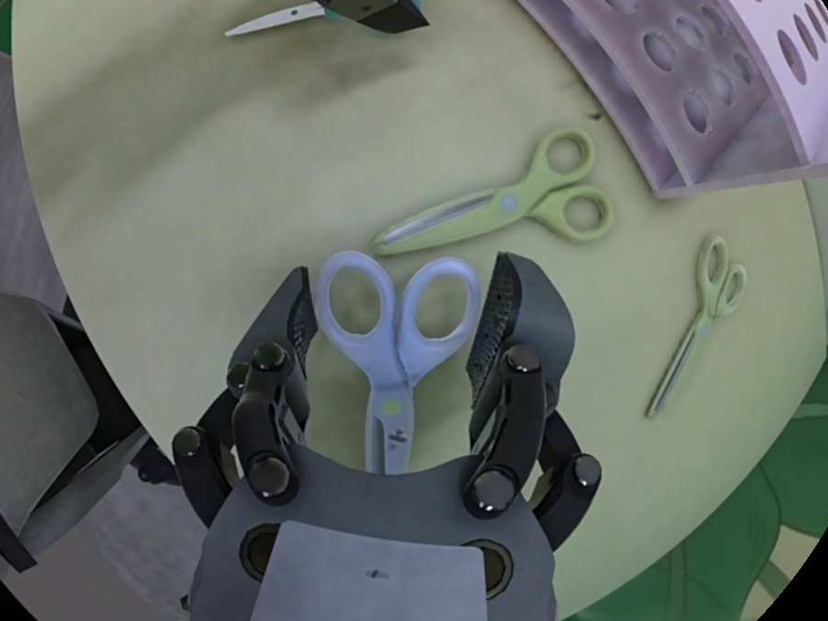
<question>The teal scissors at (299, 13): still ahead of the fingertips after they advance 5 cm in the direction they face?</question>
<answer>yes</answer>
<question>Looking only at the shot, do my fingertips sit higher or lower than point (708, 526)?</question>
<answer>higher</answer>
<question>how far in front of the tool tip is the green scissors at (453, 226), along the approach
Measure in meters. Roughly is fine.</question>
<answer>0.04 m</answer>
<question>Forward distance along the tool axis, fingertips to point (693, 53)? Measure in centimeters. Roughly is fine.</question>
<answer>9 cm</answer>
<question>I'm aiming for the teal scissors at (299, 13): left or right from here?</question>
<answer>left</answer>
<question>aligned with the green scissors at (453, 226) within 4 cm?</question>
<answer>yes</answer>
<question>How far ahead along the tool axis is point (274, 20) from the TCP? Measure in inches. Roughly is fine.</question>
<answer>5 in</answer>
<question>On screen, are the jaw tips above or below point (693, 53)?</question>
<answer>below</answer>
